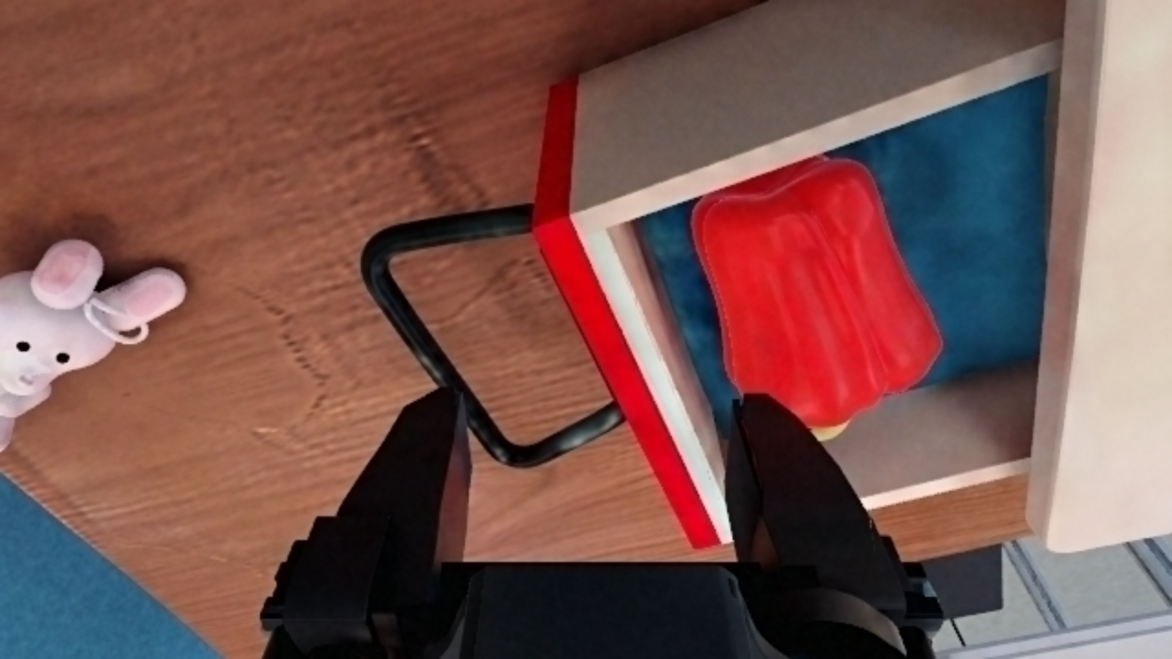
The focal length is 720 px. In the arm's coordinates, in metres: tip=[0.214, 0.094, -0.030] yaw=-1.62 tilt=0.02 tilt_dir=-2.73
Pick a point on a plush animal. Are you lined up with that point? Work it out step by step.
Plush animal: pixel (65, 301)
Spot straight below the gripper: (593, 351)
Error right in the picture ≈ -0.167 m
Error up in the picture ≈ -0.027 m (measured in the arm's xy plane; from this camera angle, the point appears above the landing spot)
Picture right, in the arm's axes = (cos(yaw), sin(yaw)) = (cos(-1.62), sin(-1.62)) = (-0.049, -0.999)
Picture up, in the arm's axes = (-sin(yaw), cos(yaw)) = (0.999, -0.049)
Move = error right · picture right + error up · picture up = -0.167 · (-0.049, -0.999) + (-0.027) · (0.999, -0.049) = (-0.019, 0.168) m
Target = tip + move = (0.214, 0.094) + (-0.019, 0.168) = (0.195, 0.262) m
Distance to move = √((-0.019)² + 0.168²) = 0.169 m
Lined up (within 0.02 m)? 0.169 ≥ 0.02, so no
